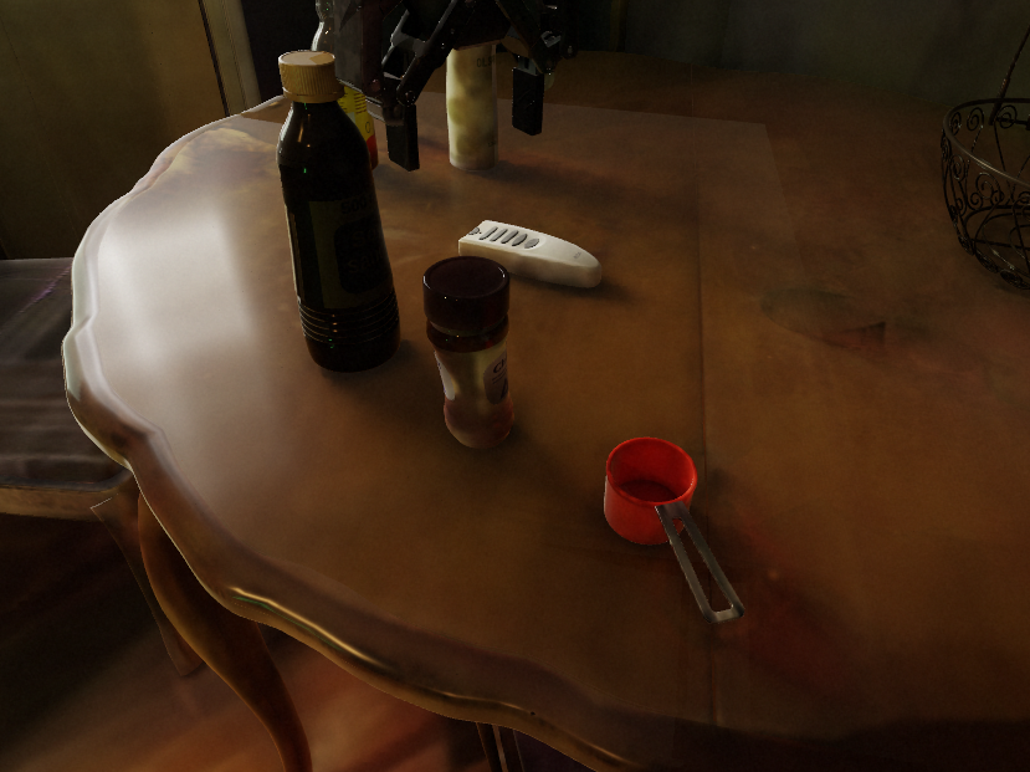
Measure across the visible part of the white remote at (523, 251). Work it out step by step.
Actual size ≈ 13.0 cm
Endpoints: (464, 237), (601, 271)
Apparent size = sqrt((601 - 464)^2 + (271 - 237)^2) = 141 px
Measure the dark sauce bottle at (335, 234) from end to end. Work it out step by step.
Actual size ≈ 18.2 cm
Endpoints: (312, 103), (359, 371)
Apparent size = sqrt((359 - 312)^2 + (371 - 103)^2) = 272 px
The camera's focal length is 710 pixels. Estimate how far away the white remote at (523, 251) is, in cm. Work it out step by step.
Depth = focal length * actual size / apparent size = 710 * 13.0 / 141 = 65.5 cm
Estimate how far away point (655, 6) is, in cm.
200.3
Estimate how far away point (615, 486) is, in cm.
38.6
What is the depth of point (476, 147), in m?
0.784
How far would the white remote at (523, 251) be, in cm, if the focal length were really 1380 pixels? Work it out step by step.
Depth = focal length * actual size / apparent size = 1380 * 13.0 / 141 = 127.2 cm
